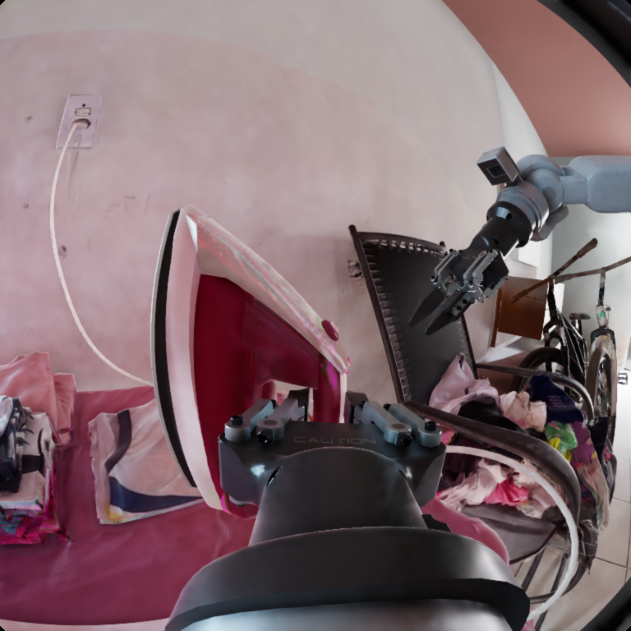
Of the two, pixel (538,459) and pixel (417,392), the one nearest the camera is pixel (538,459).
As for pixel (331,338) and the crumpled pale pink garment at (477,481), the farther away is the crumpled pale pink garment at (477,481).
Going straight from the crumpled pale pink garment at (477,481) to pixel (523,587) covers three hundred eighty-two millimetres.
From the lens, pixel (345,469) is about seventy-one millimetres away.
The depth of pixel (523,587) is four hundred eleven millimetres.
Comparing how far pixel (191,476) and pixel (577,168) are from the camera, the farther is pixel (577,168).
